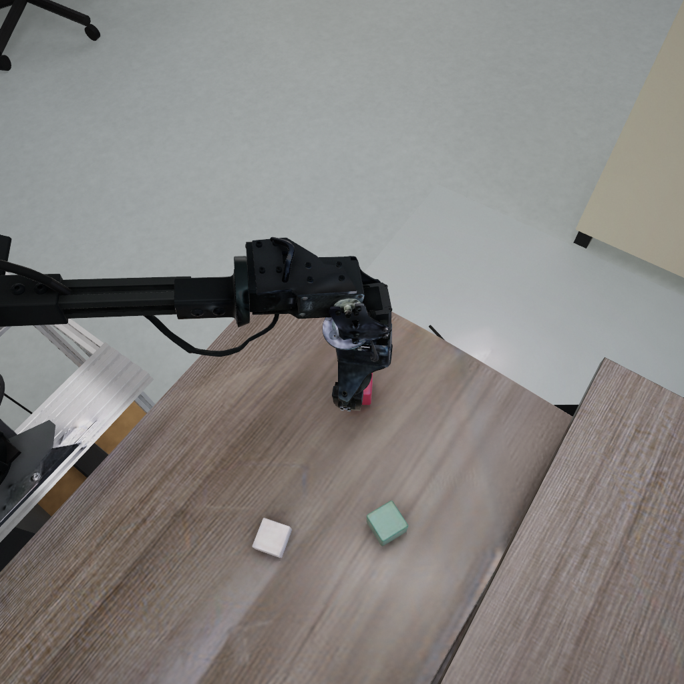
Estimate how far from the lens the green cube block at (393, 524) is. Measure in meters.
0.53 meters
Estimate the camera's range to the small white block at (274, 545). Measure in meters.
0.54 meters
Please determine whether the spot at pixel (479, 619) is closer to the camera than the spot at pixel (431, 634). (yes/no)
Yes
Taking 0.3 meters as the threshold, is the spot at pixel (357, 375) beyond it from the camera? (yes/no)
Yes
Please estimate how far the small white block at (274, 545) lies from the green cube block at (393, 524). Measure in meters.
0.12 meters
At what distance from the camera does the spot at pixel (349, 264) appear in meters?
0.40 meters
Where along the depth axis is the spot at pixel (137, 648), counting from the camera in meters?
0.52 meters
Tell me how far it is between the spot at pixel (479, 619) and the spot at pixel (349, 264). Measure in meters.
0.27 meters
